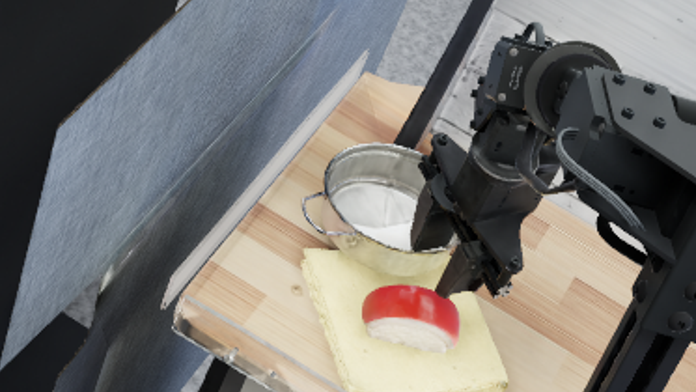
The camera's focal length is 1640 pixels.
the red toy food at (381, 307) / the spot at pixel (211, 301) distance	10.1 centimeters.
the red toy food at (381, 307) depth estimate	96.6 centimeters.
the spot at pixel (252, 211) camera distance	102.9 centimeters.
